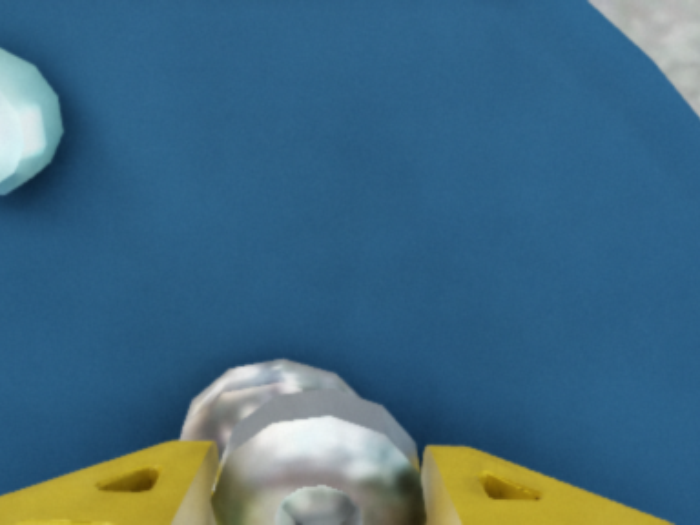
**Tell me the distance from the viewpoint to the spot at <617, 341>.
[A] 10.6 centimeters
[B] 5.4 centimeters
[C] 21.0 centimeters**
A

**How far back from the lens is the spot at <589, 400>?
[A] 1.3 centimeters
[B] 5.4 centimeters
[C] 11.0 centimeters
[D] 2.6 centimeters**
C

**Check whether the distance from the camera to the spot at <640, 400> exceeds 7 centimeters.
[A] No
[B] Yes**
B

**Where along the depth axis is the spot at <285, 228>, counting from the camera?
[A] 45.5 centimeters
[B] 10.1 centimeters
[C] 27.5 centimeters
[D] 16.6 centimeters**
B

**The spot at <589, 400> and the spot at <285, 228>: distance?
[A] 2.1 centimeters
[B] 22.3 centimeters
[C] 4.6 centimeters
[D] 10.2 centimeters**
C

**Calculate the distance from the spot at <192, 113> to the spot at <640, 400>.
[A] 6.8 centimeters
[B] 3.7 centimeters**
A

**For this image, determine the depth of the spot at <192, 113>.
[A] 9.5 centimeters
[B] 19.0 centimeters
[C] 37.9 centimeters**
A

